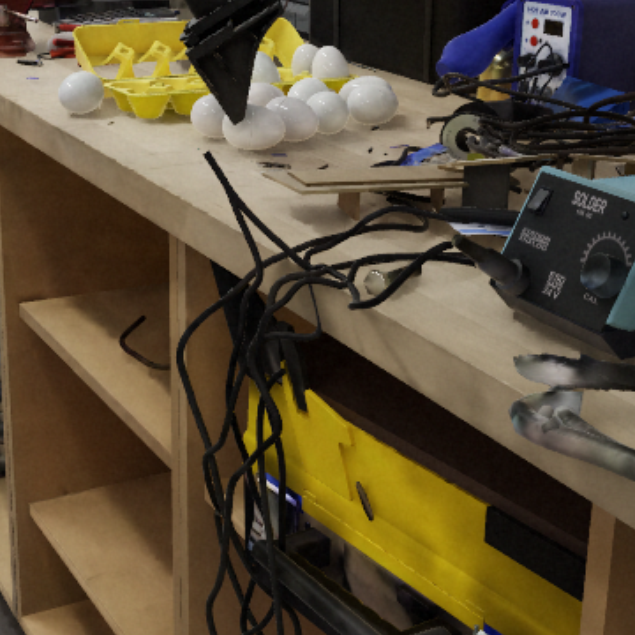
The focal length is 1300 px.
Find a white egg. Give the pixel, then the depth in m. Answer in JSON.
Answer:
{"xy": [73, 92], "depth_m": 1.409}

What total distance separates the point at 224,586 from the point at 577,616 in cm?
59.8

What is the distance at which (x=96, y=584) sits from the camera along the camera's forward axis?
1.670 meters

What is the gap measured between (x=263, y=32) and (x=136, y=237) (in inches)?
26.72

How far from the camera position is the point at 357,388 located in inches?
39.48

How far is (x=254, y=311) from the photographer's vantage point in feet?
3.401

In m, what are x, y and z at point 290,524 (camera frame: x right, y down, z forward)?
(-0.022, 0.164, 1.037)

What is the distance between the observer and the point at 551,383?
27.05 inches

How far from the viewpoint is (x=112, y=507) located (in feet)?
6.118

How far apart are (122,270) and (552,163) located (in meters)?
0.803

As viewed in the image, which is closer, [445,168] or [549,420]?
[549,420]

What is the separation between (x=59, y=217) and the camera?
1765 mm

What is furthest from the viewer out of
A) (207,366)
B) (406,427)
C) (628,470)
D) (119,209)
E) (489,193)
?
(119,209)

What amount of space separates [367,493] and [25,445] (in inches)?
39.31

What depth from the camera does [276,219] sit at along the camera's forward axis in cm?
104.6

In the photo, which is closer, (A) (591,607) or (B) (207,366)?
(A) (591,607)

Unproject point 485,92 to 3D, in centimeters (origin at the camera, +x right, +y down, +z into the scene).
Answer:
(20.6, -27.5, 157.4)

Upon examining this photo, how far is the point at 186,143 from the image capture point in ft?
4.295
